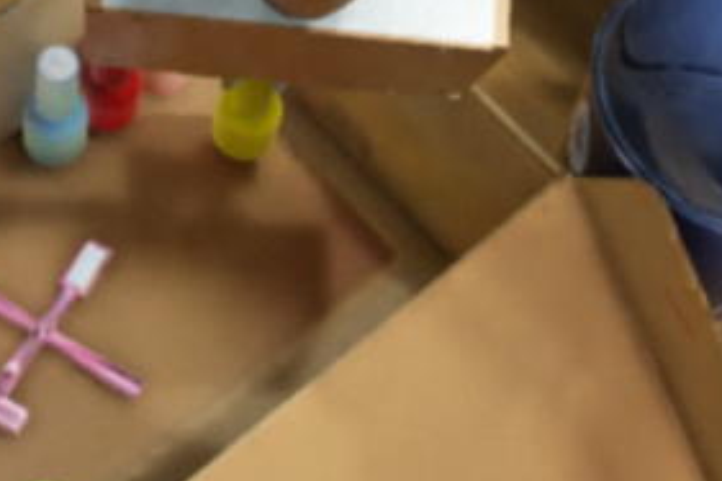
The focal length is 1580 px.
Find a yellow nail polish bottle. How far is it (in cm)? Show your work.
Location: (240, 140)
Endpoints: (213, 122), (277, 126)
Apparent size = √((277 - 213)² + (126 - 122)²) = 64 px
True size ≈ 3.1 cm
Depth = focal length · true size / apparent size = 1580 · 3.1 / 64 = 76.5 cm
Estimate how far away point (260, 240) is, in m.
0.778
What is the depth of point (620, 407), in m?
0.688
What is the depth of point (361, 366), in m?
0.621
